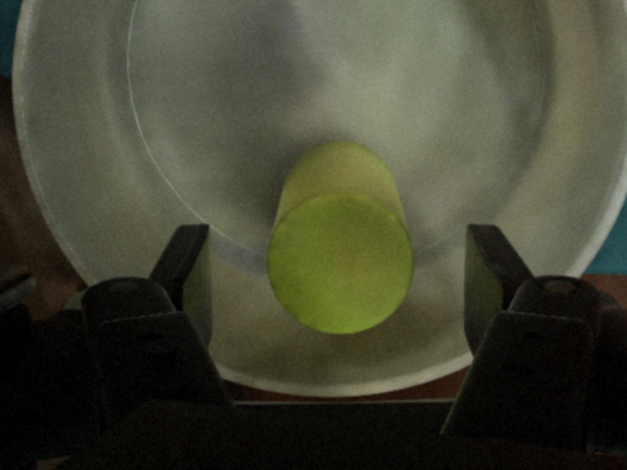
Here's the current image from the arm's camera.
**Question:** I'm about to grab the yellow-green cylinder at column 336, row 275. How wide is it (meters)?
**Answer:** 0.028 meters

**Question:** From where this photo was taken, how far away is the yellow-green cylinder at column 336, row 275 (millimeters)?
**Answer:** 187 millimeters

